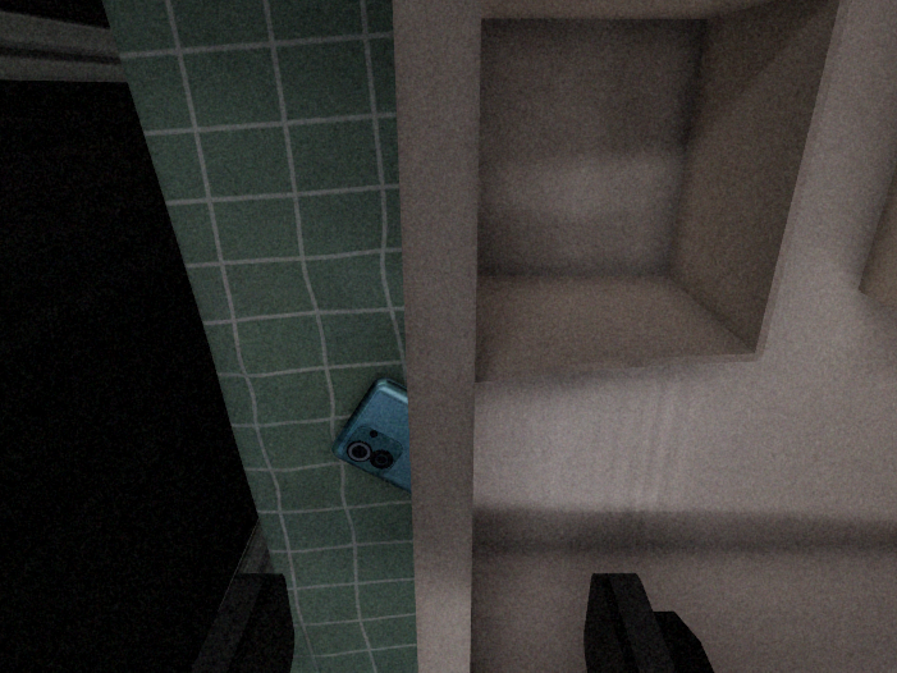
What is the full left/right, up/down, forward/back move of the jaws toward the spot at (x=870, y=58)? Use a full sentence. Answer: In gripper coordinates, the offset from the fingertips to the spot at (x=870, y=58) is 8.7 cm to the right, 8.9 cm up and 5.6 cm forward.
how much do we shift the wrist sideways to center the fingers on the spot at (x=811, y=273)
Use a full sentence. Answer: The side-to-side move that centers the gripper on the spot at (x=811, y=273) is 8.7 cm to the right.
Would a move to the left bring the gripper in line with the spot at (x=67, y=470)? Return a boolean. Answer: true
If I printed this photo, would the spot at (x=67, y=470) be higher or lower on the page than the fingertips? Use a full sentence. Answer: The spot at (x=67, y=470) is higher in the photo.
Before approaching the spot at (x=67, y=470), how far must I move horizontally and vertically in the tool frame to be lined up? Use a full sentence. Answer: To line the gripper up with the spot at (x=67, y=470) in its own frame, it should move 28.6 cm to the left and 18.0 cm down.
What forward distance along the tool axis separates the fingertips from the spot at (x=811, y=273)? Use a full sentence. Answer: Along where the gripper points, the separation between its tips and the spot at (x=811, y=273) is 5.6 cm.
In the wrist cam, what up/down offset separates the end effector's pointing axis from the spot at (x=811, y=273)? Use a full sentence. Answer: Measured in the wrist cam image, the spot at (x=811, y=273)'s vertical distance from the end effector's aim line is 4.4 cm up.
